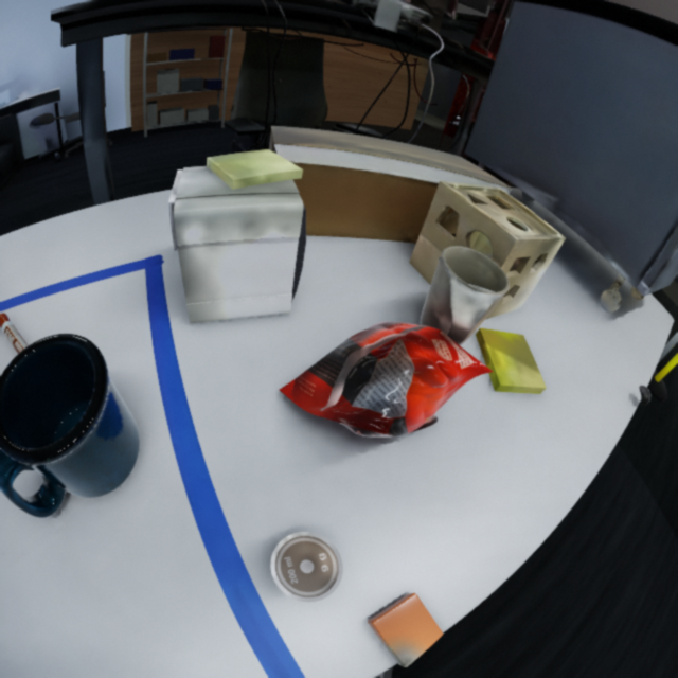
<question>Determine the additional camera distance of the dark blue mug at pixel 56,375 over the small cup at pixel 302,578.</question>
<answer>0.037 m.</answer>
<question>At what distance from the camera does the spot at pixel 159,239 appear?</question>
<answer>0.432 m.</answer>
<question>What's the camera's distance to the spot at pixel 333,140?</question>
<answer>0.458 m.</answer>
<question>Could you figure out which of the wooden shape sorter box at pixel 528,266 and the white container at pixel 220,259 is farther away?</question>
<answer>The wooden shape sorter box.</answer>
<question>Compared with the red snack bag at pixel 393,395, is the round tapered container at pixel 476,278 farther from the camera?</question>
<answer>Yep.</answer>
